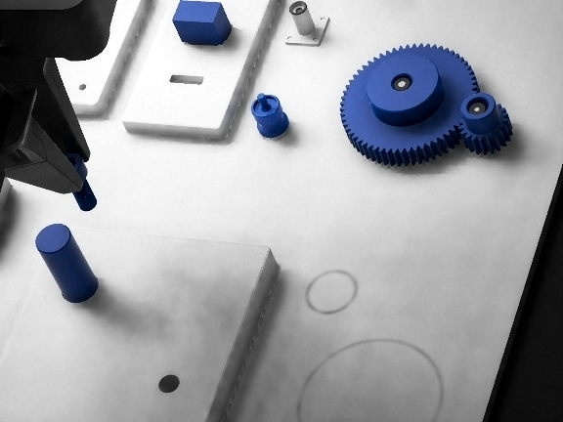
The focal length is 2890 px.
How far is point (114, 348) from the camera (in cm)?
123.4
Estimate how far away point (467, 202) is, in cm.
124.3
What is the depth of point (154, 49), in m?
1.343
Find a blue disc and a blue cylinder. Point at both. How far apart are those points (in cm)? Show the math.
Blue disc: pixel (432, 104), depth: about 126.2 cm
Blue cylinder: pixel (68, 269), depth: about 123.9 cm
Offset across the image: about 17.4 cm
Depth offset = 126.2 - 123.9 = 2.3 cm
Straight-line distance = sqrt(offset across the image^2 + depth offset^2) = sqrt(17.4^2 + 2.3^2) = 17.6 cm
